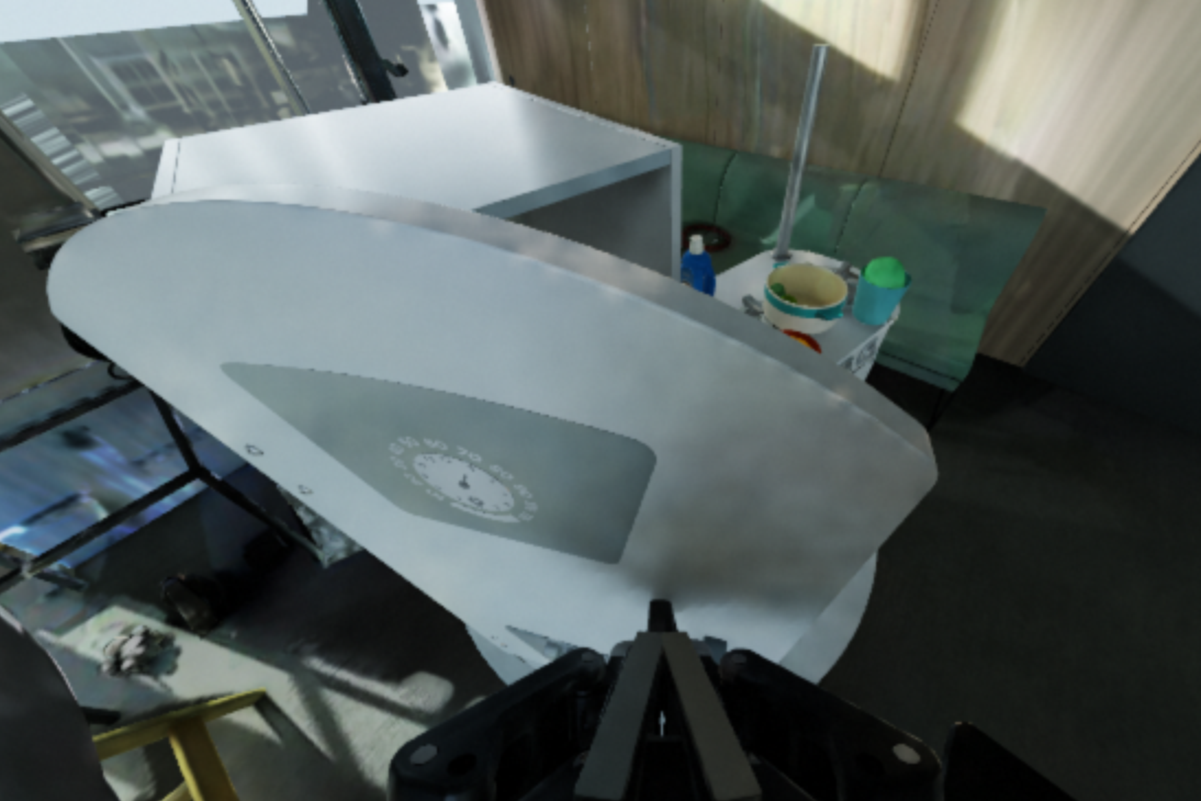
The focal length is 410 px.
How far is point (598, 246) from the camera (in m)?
0.38
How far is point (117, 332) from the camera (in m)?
0.12
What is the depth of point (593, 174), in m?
0.22
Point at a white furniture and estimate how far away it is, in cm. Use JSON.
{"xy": [751, 470], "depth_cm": 9.4}
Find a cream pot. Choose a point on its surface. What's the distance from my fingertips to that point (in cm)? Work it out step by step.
Where the fingertips would meet: at (660, 623), depth ≈ 17.9 cm
Cream pot: at (824, 286), depth ≈ 69.4 cm
Forward = object depth - fingertip depth = 69.4 - 17.9 = 51.5 cm
Right of the fingertips ≈ 28.4 cm
Down from the fingertips ≈ -24.7 cm
Total distance = sqrt(forward^2 + right^2 + down^2) = sqrt(51.5^2 + 28.4^2 + (-24.7)^2) = 63.8 cm
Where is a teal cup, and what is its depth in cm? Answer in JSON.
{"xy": [870, 306], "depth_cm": 67.0}
